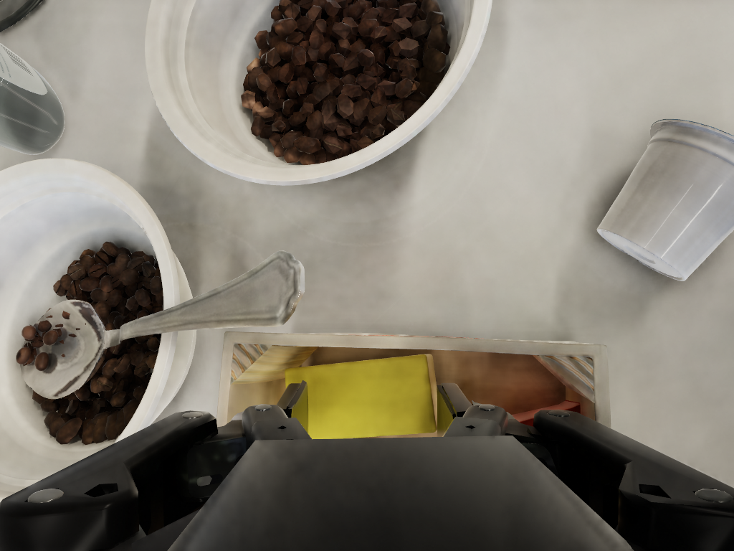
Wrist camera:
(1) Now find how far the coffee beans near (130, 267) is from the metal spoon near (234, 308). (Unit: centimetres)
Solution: 12.1 centimetres
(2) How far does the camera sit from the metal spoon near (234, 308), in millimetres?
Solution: 164 millimetres
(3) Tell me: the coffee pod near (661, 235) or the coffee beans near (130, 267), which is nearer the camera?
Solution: the coffee pod
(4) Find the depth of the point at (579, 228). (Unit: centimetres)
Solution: 21.9 centimetres
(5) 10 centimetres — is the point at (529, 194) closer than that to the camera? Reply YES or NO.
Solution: NO
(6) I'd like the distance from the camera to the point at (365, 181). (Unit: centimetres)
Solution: 24.7 centimetres
